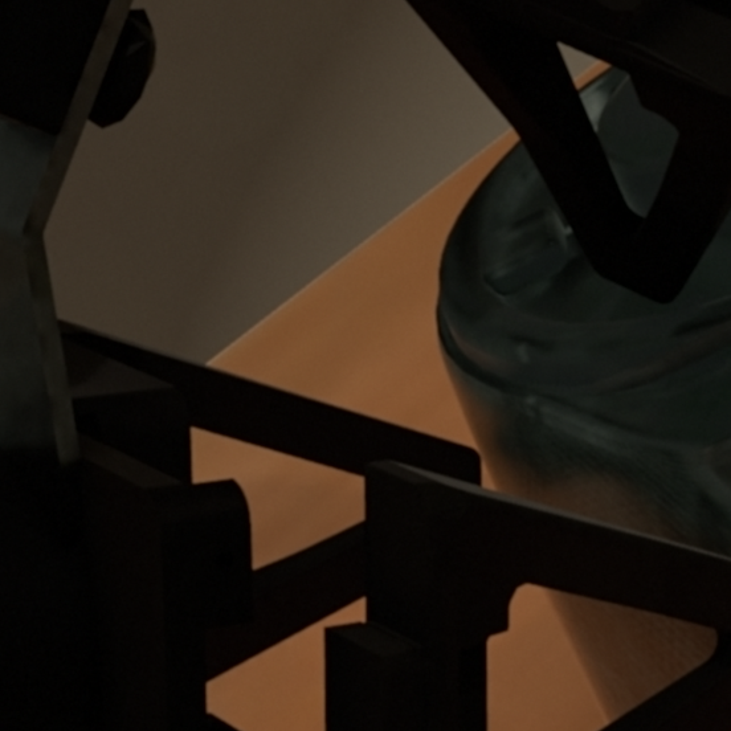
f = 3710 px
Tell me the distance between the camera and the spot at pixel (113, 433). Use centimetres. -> 54.2 cm
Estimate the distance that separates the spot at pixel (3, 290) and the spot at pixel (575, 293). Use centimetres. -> 12.7 cm
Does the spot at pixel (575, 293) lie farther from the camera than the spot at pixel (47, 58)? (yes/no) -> yes
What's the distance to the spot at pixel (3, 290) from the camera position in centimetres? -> 52.5 cm
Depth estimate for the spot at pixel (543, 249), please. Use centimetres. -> 63.0 cm
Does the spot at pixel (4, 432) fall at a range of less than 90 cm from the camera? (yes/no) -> yes
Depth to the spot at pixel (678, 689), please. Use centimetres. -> 52.9 cm
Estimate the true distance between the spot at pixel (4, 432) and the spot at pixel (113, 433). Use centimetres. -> 1.9 cm
